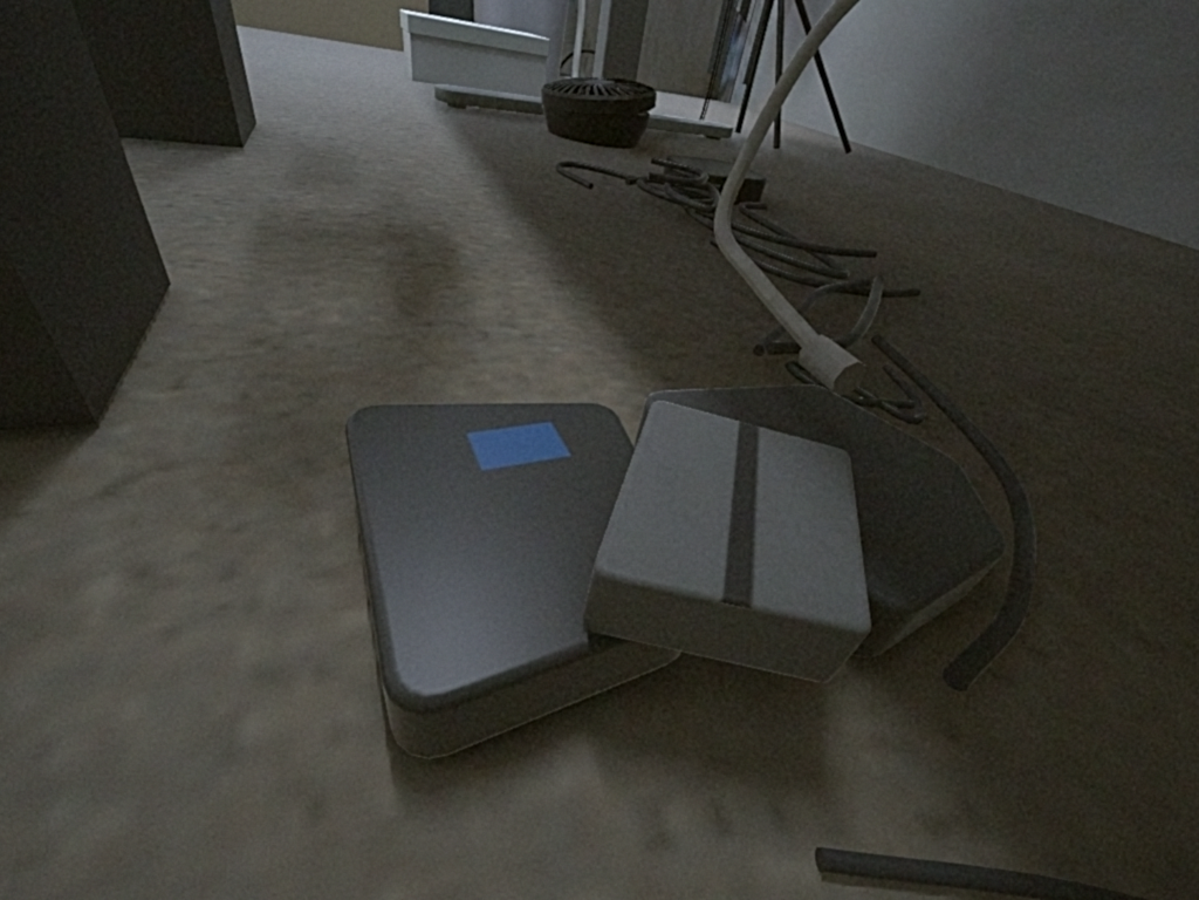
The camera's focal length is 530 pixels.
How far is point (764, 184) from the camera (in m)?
0.729
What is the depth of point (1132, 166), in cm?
115.0
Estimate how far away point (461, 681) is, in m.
0.126
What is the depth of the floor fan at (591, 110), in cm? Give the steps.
Real span ~ 19.1 cm
Edge pixels: (542, 105), (649, 116)
Apparent span = sqrt((649 - 542)**2 + (116 - 105)**2) = 108 px
Depth = focal length * real span / apparent span = 530 * 19.1 / 108 = 93.7 cm
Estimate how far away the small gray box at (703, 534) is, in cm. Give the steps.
Real span ~ 6.8 cm
Edge pixels: (612, 512), (865, 575)
Apparent span = sqrt((865 - 612)**2 + (575 - 512)**2) = 261 px
Depth = focal length * real span / apparent span = 530 * 6.8 / 261 = 13.8 cm
